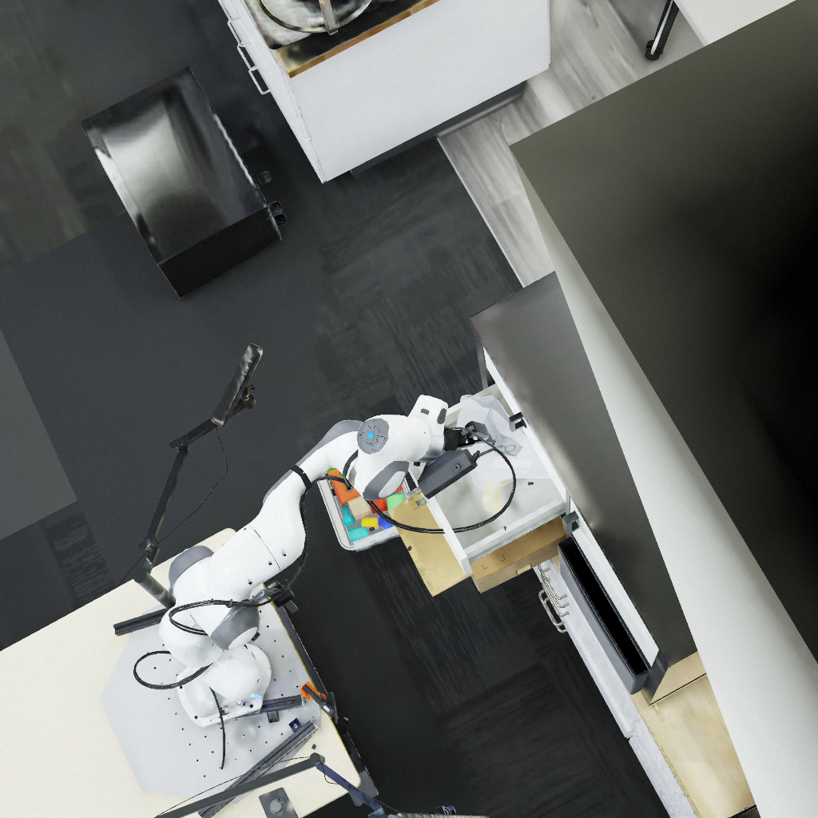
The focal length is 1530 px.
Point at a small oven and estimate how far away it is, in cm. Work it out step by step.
Pixel: (168, 207)
Edge pixels: (135, 93), (236, 265)
Apparent size = sqrt((236 - 135)**2 + (265 - 93)**2) = 199 px
True size ~ 60.3 cm
Depth = focal length * true size / apparent size = 1530 * 60.3 / 199 = 463.6 cm
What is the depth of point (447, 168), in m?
4.861
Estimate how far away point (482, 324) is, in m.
2.969
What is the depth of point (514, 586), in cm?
445.2
